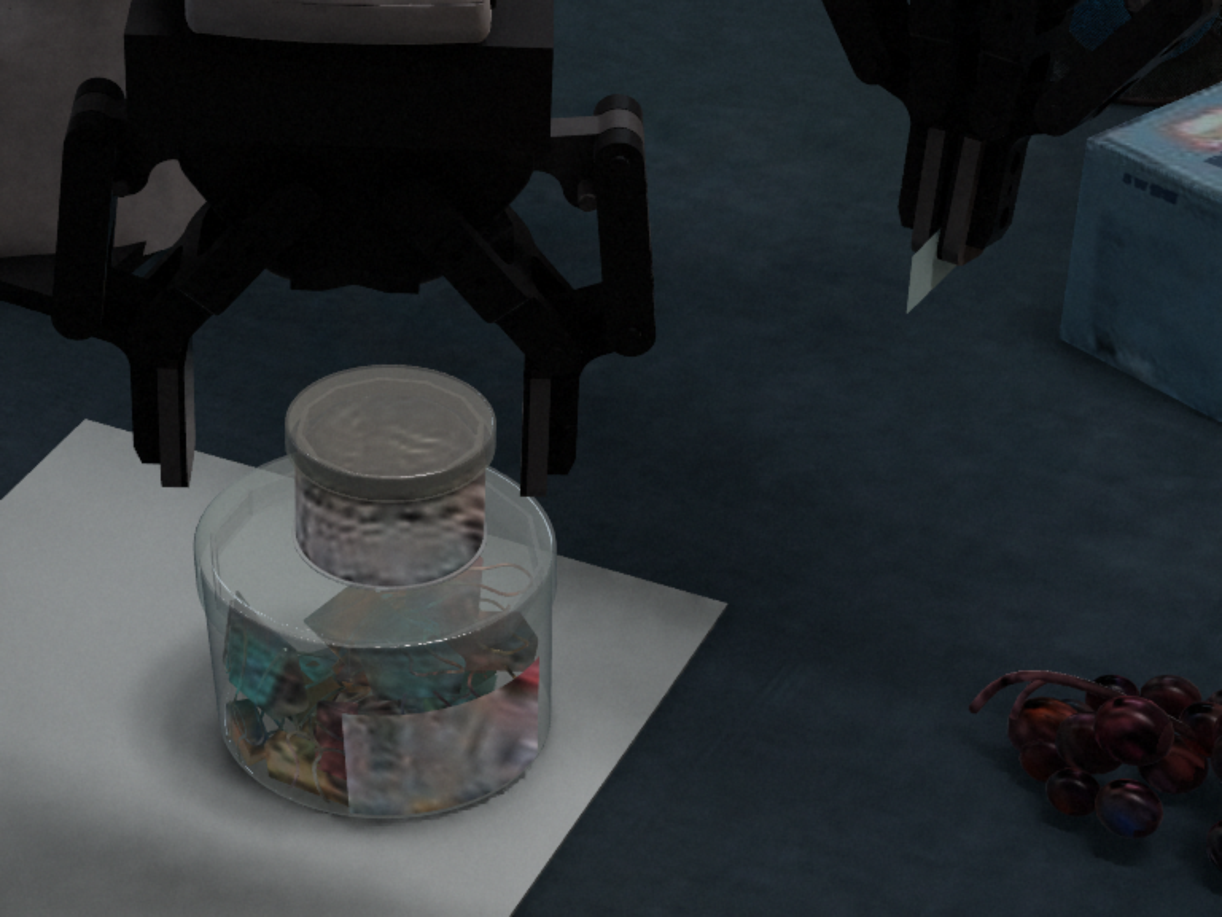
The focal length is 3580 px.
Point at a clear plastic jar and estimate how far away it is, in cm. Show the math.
Location: (457, 728)
Edges: (218, 718), (550, 711)
Apparent span = √((550 - 218)² + (718 - 711)²) = 332 px
True span ≈ 9.5 cm
Depth = focal length · true span / apparent span = 3580 · 9.5 / 332 = 102.4 cm
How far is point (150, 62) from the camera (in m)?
0.753
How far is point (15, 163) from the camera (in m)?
1.234
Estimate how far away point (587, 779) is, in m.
1.030
